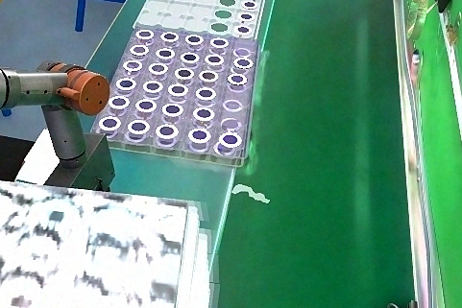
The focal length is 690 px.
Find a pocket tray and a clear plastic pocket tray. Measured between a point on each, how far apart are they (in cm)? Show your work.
Pocket tray: at (200, 158), depth ≈ 130.5 cm
Clear plastic pocket tray: at (226, 119), depth ≈ 136.4 cm
Difference across the image ≈ 9.1 cm
Depth difference = 136.4 − 130.5 = 5.9 cm
Distance = √(difference across the image² + depth difference²) = √(9.1² + 5.9²) = 10.8 cm
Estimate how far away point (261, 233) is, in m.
1.157
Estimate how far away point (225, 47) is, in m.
1.589
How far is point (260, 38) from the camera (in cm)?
168.4
